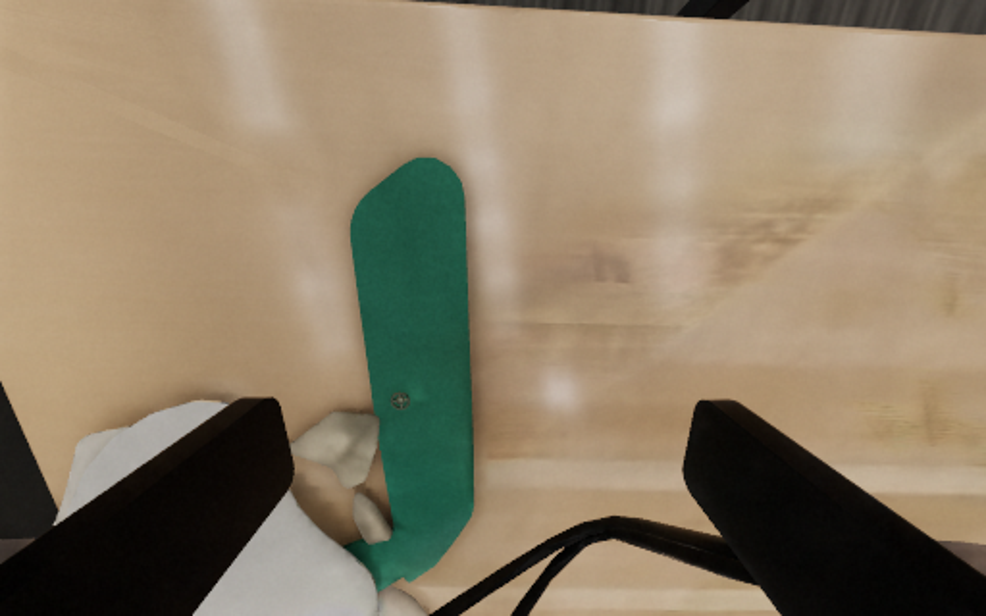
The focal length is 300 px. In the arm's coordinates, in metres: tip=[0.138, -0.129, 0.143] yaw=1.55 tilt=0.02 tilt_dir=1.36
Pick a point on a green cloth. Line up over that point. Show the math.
Green cloth: pixel (415, 231)
Where the gripper would land: (488, 295)
Error right in the picture ≈ -0.041 m
Error up in the picture ≈ 0.038 m
Picture right, in the arm's axes = (cos(yaw), sin(yaw)) = (cos(1.55), sin(1.55)) = (0.021, 1.000)
Picture up, in the arm's axes = (-sin(yaw), cos(yaw)) = (-1.000, 0.021)
Move = error right * picture right + error up * picture up = -0.041 * (0.021, 1.000) + 0.038 * (-1.000, 0.021) = (-0.039, -0.040) m
Goal = tip + move = (0.138, -0.129) + (-0.039, -0.040) = (0.099, -0.169) m
Length of the move = sqrt((-0.039)^2 + (-0.040)^2) = 0.056 m
Already lined up (within 0.02 m)? 0.056 >= 0.02, so no
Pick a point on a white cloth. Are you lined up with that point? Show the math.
White cloth: pixel (353, 437)
Where the gripper would land: (488, 295)
Error right in the picture ≈ -0.090 m
Error up in the picture ≈ -0.094 m
Picture right, in the arm's axes = (cos(yaw), sin(yaw)) = (cos(1.55), sin(1.55)) = (0.021, 1.000)
Picture up, in the arm's axes = (-sin(yaw), cos(yaw)) = (-1.000, 0.021)
Move = error right * picture right + error up * picture up = -0.090 * (0.021, 1.000) + (-0.094) * (-1.000, 0.021) = (0.092, -0.092) m
Goal = tip + move = (0.138, -0.129) + (0.092, -0.092) = (0.230, -0.221) m
Length of the move = sqrt(0.092^2 + (-0.092)^2) = 0.130 m
Lined up (within 0.02 m)? 0.130 >= 0.02, so no
